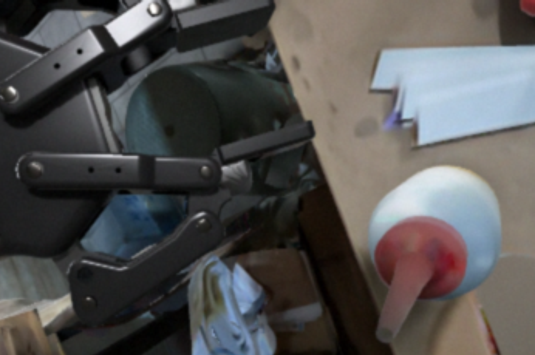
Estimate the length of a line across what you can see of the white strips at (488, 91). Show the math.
Real size ≈ 4.2 cm
Edges: (487, 46), (490, 130)
Size in pixels = sqrt((490 - 487)^2 + (130 - 46)^2) = 84 px
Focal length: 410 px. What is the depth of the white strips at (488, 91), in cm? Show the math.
Depth = focal length * real size / size in pixels = 410 * 4.2 / 84 = 20.5 cm
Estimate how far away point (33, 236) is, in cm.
14.2
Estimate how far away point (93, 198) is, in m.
0.145
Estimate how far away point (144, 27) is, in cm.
14.3
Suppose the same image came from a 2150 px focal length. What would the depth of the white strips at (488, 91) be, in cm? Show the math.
Depth = focal length * real size / size in pixels = 2150 * 4.2 / 84 = 107.5 cm
